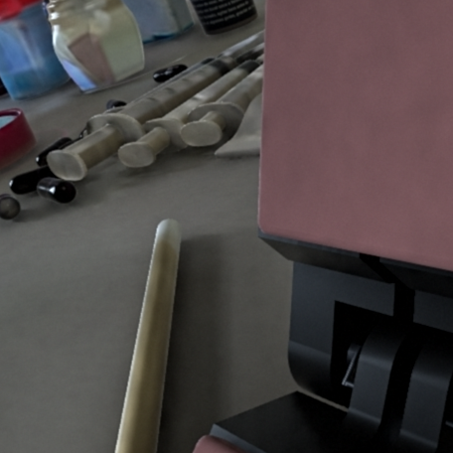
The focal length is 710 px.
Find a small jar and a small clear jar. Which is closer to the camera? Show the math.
Small jar: pixel (31, 61), depth ≈ 40.3 cm
Small clear jar: pixel (95, 20), depth ≈ 35.8 cm
Comparison: 35.8 < 40.3
Closer to the camera: small clear jar
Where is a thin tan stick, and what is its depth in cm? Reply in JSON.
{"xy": [136, 449], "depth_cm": 9.9}
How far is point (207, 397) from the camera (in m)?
0.11
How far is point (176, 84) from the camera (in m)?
0.26
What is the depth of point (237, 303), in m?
0.14
